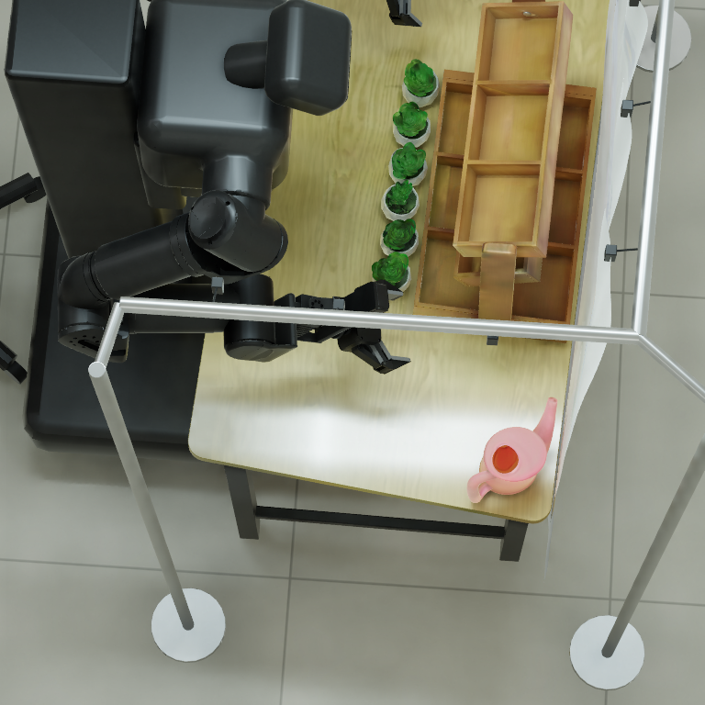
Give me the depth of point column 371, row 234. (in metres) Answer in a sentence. I'd say 4.56 m.
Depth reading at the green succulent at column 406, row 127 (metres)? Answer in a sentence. I'd estimate 4.55 m.
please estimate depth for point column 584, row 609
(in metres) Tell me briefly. Depth: 5.13 m.
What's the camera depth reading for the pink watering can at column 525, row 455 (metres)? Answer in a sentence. It's about 4.33 m away.
